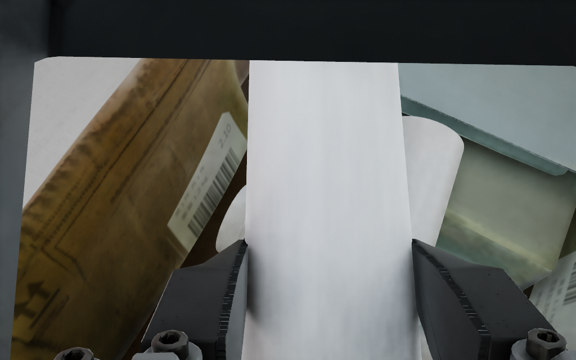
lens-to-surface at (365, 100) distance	13.5 cm.
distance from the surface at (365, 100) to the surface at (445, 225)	19.3 cm.
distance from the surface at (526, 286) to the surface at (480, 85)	12.2 cm.
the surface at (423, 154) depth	26.7 cm.
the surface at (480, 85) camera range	30.4 cm.
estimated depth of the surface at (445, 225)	30.9 cm.
